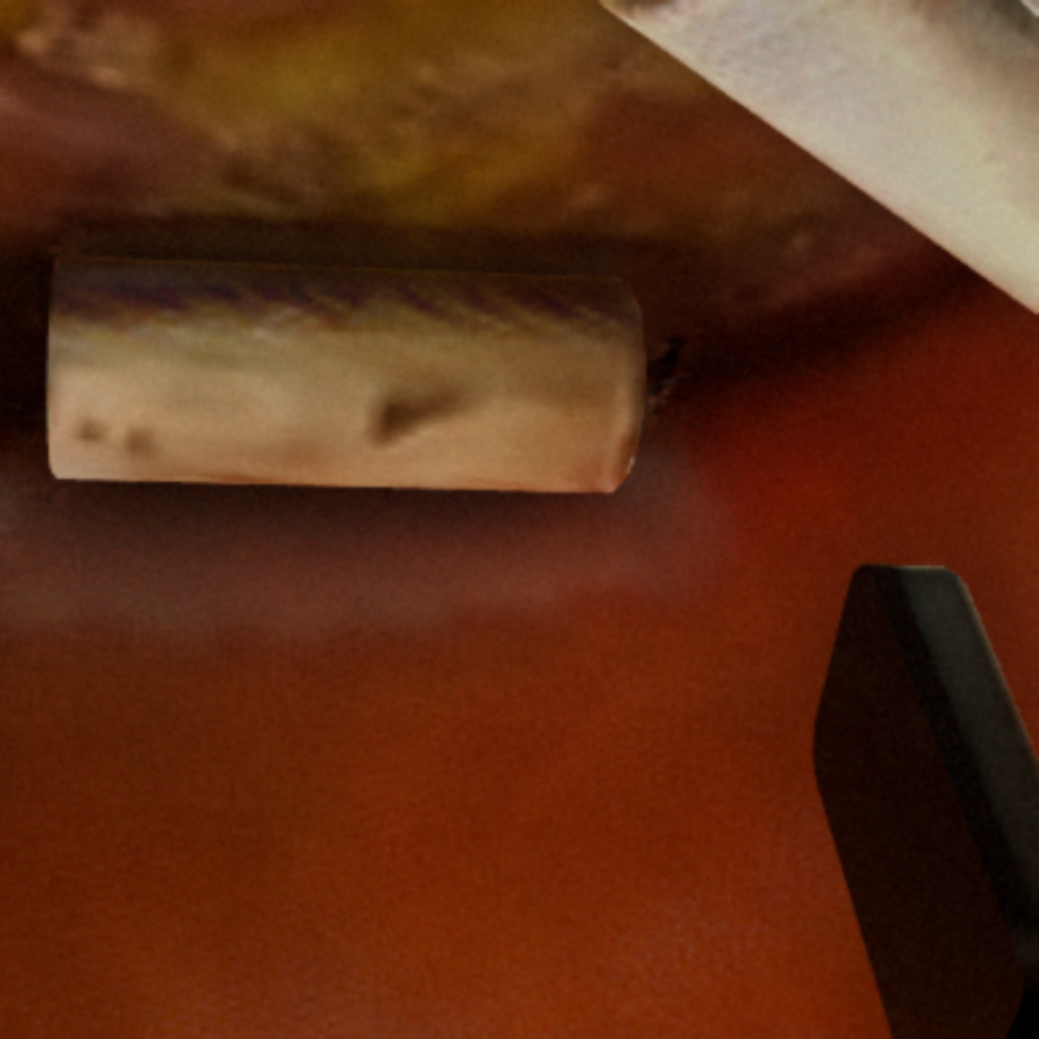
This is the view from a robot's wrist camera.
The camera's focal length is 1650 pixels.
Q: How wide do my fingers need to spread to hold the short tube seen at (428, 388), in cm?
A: 2.2 centimeters
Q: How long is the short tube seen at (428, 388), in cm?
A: 5.7 centimeters
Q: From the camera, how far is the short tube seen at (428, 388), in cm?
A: 15.8 centimeters
